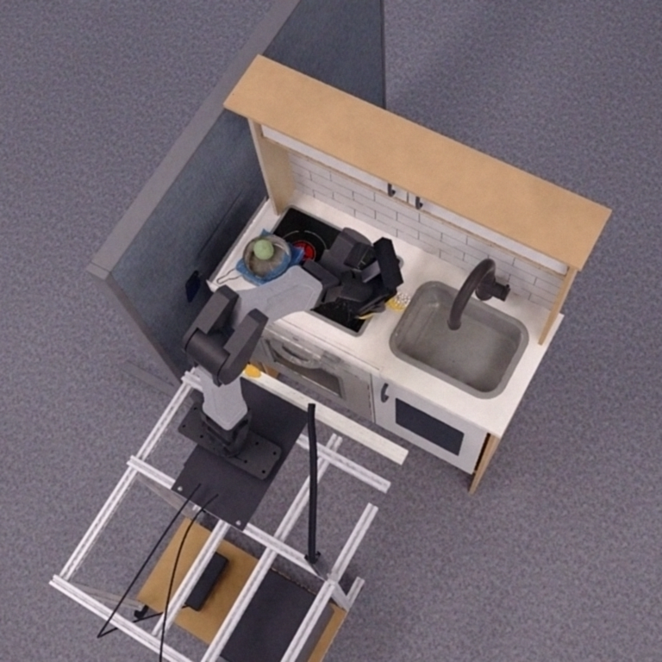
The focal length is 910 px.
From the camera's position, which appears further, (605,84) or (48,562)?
(605,84)

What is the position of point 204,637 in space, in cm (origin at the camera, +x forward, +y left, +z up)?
(216.0, 29.9, -72.5)

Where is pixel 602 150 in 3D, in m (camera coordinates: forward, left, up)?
(2.652, -0.788, 0.525)

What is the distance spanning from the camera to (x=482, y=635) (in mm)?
2202

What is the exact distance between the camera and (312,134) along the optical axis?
1.483 m

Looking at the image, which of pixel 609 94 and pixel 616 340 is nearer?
pixel 616 340

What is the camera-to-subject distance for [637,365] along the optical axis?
2415mm

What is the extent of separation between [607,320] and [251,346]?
1382 millimetres

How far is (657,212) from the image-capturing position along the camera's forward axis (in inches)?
101.15

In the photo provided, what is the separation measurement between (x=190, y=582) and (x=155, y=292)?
576 millimetres

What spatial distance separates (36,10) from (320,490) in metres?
1.839

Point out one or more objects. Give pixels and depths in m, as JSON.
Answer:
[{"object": "toy oven door", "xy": [293, 355], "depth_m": 2.042}, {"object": "silver metal saucepan", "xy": [250, 262], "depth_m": 1.876}]

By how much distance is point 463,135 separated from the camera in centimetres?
270.1

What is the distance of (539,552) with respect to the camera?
7.422ft

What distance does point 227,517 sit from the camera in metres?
1.698

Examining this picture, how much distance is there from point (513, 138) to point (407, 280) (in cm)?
103.0

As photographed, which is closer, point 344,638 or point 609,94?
point 344,638

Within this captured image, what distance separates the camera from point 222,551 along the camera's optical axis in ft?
7.312
